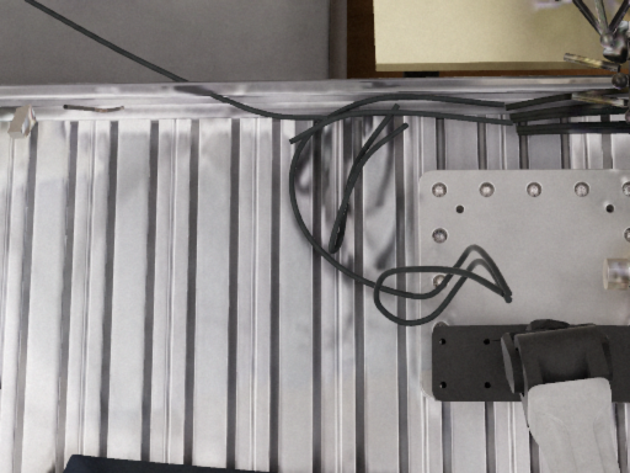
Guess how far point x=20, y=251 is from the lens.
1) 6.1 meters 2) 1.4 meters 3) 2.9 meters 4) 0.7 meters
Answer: 2
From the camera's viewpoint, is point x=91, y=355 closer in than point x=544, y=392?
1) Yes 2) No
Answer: 2
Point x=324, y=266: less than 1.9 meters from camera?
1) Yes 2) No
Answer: 1
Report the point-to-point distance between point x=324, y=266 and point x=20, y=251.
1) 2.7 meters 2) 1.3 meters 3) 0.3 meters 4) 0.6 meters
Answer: 3
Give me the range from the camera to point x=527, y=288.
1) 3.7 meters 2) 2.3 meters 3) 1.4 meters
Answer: 3
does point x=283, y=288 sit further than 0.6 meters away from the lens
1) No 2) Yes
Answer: 2
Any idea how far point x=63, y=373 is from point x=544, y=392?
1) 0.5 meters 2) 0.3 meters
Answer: 1
